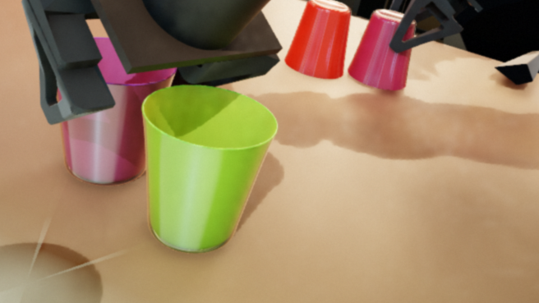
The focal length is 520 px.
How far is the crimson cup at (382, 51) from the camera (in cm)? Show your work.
True size ~ 9.9 cm
Endpoints: (374, 86), (393, 10)
Size in pixels = sqrt((393 - 374)**2 + (86 - 10)**2) = 78 px
Depth = focal length * true size / size in pixels = 520 * 9.9 / 78 = 66.0 cm
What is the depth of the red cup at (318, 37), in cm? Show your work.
True size ~ 6.3 cm
Endpoints: (295, 31), (346, 44)
Size in pixels = sqrt((346 - 295)**2 + (44 - 31)**2) = 53 px
Depth = focal length * true size / size in pixels = 520 * 6.3 / 53 = 61.8 cm
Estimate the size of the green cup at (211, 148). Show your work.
True size ~ 10.0 cm
Endpoints: (208, 86), (216, 249)
Size in pixels = sqrt((216 - 208)**2 + (249 - 86)**2) = 163 px
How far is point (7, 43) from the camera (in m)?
0.513
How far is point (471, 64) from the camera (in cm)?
84.7
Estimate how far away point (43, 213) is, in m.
0.311
